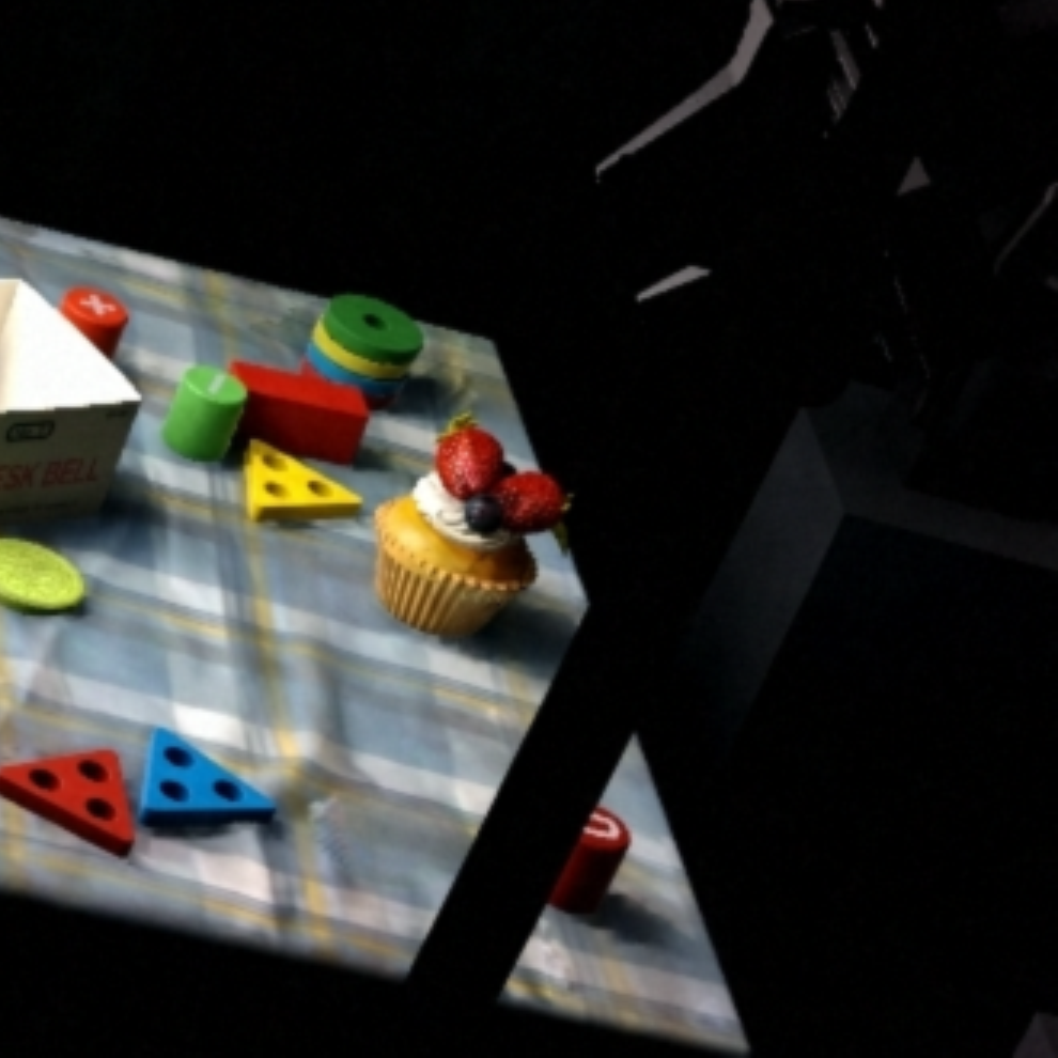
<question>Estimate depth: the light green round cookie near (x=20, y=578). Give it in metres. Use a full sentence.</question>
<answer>The range from the camera to the light green round cookie near (x=20, y=578) is 1.52 m.</answer>
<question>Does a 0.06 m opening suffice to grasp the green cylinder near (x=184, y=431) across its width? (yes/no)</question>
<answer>yes</answer>
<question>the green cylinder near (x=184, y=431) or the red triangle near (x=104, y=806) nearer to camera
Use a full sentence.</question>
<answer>Measured from the camera, the closer of the green cylinder near (x=184, y=431) and the red triangle near (x=104, y=806) is the red triangle.</answer>
